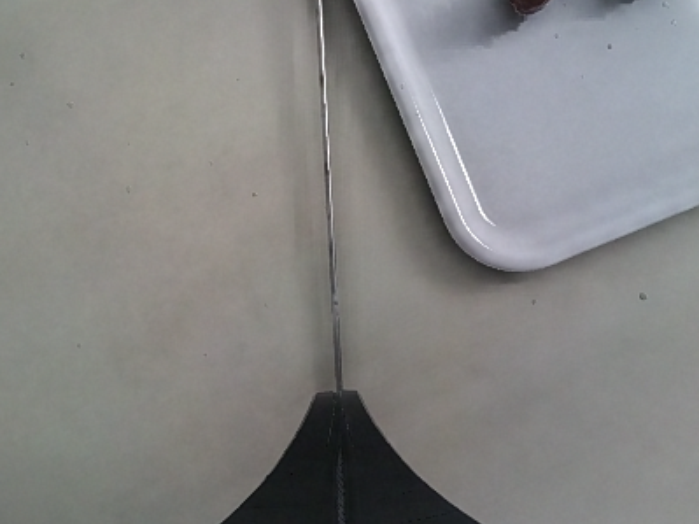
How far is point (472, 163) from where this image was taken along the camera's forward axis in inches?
7.51

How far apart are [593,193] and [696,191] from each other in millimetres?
36

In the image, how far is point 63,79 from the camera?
0.619ft

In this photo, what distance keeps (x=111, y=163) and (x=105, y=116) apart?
2.1 centimetres

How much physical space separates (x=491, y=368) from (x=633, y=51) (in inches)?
5.66

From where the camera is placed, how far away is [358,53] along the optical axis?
19.5cm

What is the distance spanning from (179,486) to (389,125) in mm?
180

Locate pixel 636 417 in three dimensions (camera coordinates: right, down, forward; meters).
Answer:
(0.120, 0.066, 0.192)

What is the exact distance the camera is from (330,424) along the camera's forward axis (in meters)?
0.096

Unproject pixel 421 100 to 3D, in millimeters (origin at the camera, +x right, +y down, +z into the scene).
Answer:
(28, -65, 184)

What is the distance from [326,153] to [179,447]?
14.0cm

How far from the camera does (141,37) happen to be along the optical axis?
191 mm

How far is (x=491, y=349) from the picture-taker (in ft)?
0.627

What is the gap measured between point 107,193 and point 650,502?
266mm

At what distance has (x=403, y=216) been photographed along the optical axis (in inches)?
7.56

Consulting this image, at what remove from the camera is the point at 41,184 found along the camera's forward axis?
186 millimetres

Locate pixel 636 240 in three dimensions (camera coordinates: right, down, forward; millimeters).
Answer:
(120, -8, 196)

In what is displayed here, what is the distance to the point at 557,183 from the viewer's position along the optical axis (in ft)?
0.630
